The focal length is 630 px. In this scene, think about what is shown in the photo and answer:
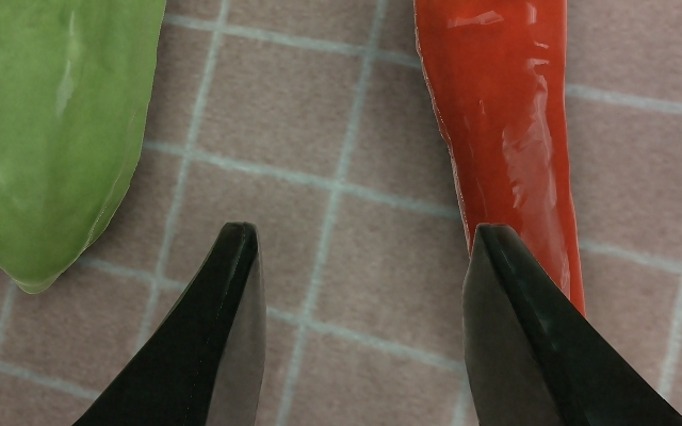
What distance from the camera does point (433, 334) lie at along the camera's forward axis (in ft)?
0.559

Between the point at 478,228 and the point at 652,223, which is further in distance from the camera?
the point at 652,223

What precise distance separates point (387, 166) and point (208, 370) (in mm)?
110

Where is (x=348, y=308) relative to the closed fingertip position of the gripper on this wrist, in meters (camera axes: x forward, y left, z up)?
(0.063, 0.002, -0.018)

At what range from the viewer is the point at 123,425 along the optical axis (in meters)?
0.068

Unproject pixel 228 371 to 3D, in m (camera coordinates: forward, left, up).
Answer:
(0.083, 0.015, -0.021)

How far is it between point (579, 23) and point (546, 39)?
0.122 feet

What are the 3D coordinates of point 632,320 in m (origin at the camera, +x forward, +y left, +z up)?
(0.160, -0.074, -0.027)

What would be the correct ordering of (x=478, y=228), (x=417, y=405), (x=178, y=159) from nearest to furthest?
(x=478, y=228), (x=417, y=405), (x=178, y=159)

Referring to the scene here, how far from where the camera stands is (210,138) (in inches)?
7.44

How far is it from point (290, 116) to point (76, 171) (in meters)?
0.060

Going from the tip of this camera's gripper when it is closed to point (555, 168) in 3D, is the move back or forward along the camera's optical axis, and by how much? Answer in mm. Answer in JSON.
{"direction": "forward", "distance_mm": 30}

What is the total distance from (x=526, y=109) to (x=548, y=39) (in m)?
0.015

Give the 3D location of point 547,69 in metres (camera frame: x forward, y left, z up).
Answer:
(0.140, -0.046, 0.032)

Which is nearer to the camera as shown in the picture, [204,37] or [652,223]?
[652,223]

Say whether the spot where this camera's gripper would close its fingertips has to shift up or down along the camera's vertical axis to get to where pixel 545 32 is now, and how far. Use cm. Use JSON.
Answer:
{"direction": "up", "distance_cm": 4.8}

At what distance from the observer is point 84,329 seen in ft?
0.635

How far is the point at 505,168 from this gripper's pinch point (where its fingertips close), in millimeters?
48

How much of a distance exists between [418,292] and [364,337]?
0.064 ft

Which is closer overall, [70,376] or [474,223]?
[474,223]

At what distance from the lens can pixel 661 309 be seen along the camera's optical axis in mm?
159

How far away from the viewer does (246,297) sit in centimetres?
9.2

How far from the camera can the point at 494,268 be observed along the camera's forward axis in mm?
92

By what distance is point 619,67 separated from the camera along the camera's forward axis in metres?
0.166

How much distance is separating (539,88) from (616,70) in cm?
4.0

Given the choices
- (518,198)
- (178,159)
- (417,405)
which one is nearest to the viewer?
(518,198)

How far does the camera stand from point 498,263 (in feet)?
0.303
